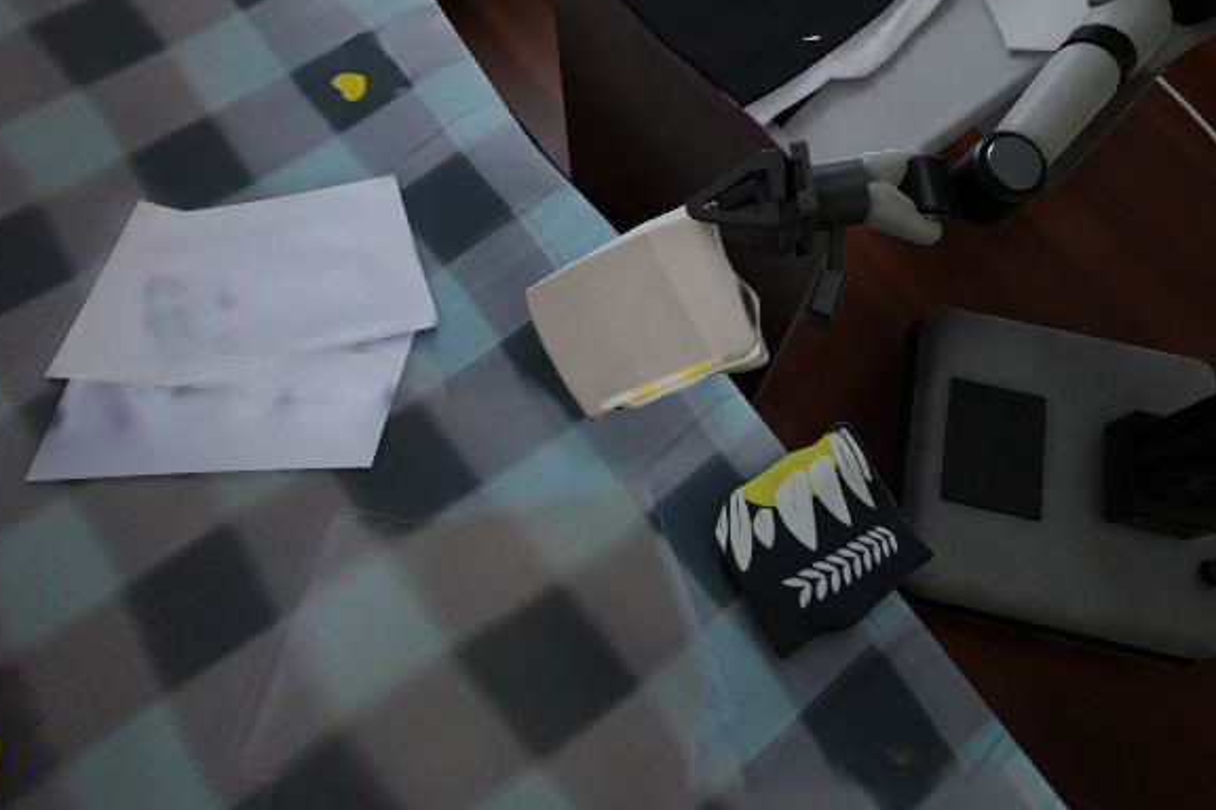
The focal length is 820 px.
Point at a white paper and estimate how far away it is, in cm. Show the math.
Position in the image: (374, 368)
Endpoints: (40, 448), (392, 398)
Apparent size = √((392 - 40)² + (448 - 398)²) = 356 px
Physical size ≈ 33.3 cm
Depth = focal length × physical size / apparent size = 820 × 33.3 / 356 = 76.7 cm
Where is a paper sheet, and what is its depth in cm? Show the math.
Position in the image: (317, 245)
Endpoints: (145, 302), (415, 246)
Apparent size = √((415 - 145)² + (302 - 246)²) = 276 px
Physical size ≈ 28.3 cm
Depth = focal length × physical size / apparent size = 820 × 28.3 / 276 = 84.1 cm
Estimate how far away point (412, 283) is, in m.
0.843
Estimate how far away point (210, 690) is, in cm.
69.7
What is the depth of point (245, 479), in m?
0.758
